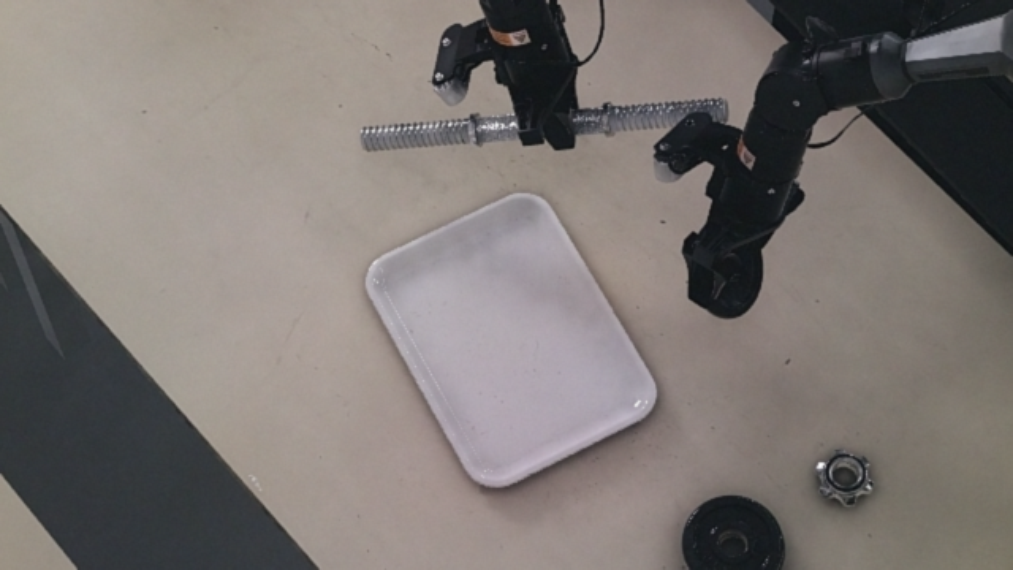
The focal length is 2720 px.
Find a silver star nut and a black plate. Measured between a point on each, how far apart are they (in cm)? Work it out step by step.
Silver star nut: pixel (849, 501), depth ≈ 250.6 cm
Black plate: pixel (762, 542), depth ≈ 247.0 cm
Difference across the image ≈ 9.1 cm
Depth difference = 250.6 - 247.0 = 3.6 cm
Total distance = √(difference across the image² + depth difference²) = √(9.1² + 3.6²) = 9.8 cm
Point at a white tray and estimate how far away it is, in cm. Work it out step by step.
Position in the image: (573, 374)
Opposite edges: (419, 388), (599, 289)
Span in the image = √((599 - 419)² + (388 - 289)²) = 205 px
Real span ≈ 19.8 cm
Distance from the camera = focal length × real span / span in the image = 2720 × 19.8 / 205 = 262.7 cm
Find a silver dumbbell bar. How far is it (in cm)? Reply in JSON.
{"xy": [421, 133], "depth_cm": 258.9}
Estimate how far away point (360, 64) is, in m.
2.71
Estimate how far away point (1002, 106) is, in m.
2.65
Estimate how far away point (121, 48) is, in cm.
271.7
